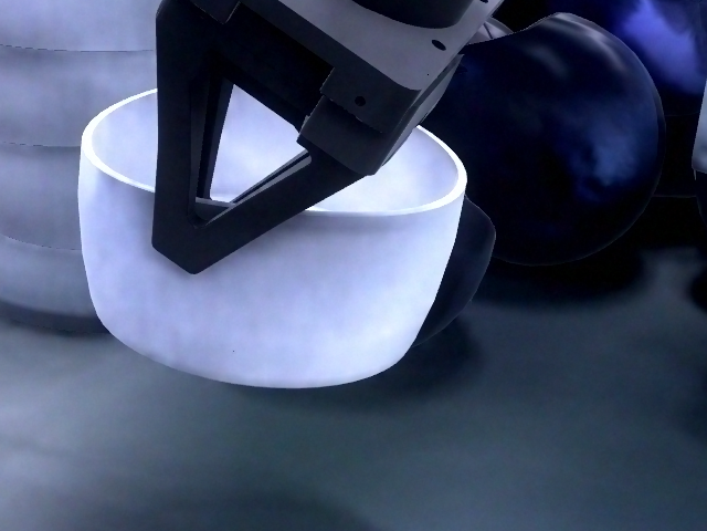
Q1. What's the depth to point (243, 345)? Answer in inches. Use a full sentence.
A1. From the lens, point (243, 345) is about 23.9in away.

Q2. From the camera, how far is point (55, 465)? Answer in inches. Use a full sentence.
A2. Point (55, 465) is at a depth of 28.9in.

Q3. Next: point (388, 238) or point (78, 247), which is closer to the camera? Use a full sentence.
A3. Weighing point (388, 238) against point (78, 247) for camera distance, the nearer is point (388, 238).

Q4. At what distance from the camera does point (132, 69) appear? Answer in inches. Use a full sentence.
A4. From where the picture was taken, point (132, 69) is about 31.1in away.

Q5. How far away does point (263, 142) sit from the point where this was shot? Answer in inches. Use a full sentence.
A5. Point (263, 142) appears at a camera distance of 27.2in.

